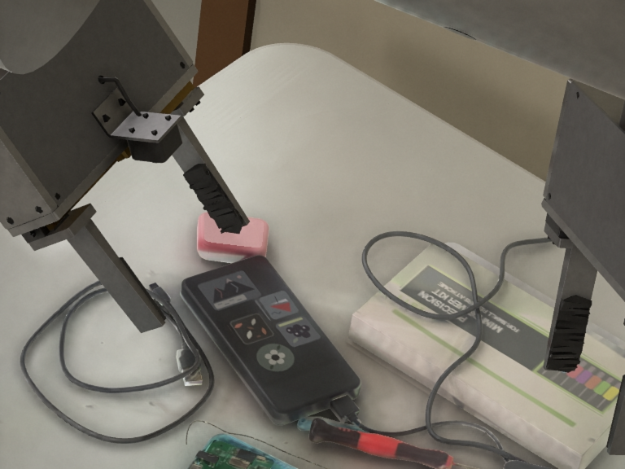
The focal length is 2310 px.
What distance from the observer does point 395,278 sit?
1.652 meters

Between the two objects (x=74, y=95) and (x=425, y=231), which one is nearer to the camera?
(x=74, y=95)

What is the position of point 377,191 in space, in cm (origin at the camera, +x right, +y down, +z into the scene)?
(4.9, -3.2, 175.5)

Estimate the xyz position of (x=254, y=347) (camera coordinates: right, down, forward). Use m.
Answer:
(-0.040, 0.078, 1.601)

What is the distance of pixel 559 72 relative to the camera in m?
0.558

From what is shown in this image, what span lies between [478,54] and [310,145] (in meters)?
0.191

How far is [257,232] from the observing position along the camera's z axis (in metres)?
1.682

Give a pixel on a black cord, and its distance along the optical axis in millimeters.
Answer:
(421, 312), 1625 millimeters

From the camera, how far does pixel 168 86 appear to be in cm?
141.1

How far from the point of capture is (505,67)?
1880 mm

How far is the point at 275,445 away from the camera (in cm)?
155.7

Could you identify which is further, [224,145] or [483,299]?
[224,145]

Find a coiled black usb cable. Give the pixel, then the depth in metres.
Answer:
[185,362], 1.592 metres

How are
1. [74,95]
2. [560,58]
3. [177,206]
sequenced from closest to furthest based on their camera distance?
1. [560,58]
2. [74,95]
3. [177,206]

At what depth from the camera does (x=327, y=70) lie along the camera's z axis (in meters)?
1.853

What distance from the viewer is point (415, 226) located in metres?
1.731

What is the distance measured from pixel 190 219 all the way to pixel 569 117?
1.388ft

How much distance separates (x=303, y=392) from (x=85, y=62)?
1.060 ft

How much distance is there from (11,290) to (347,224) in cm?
25.9

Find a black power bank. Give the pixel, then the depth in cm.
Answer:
(273,315), 162.5 cm
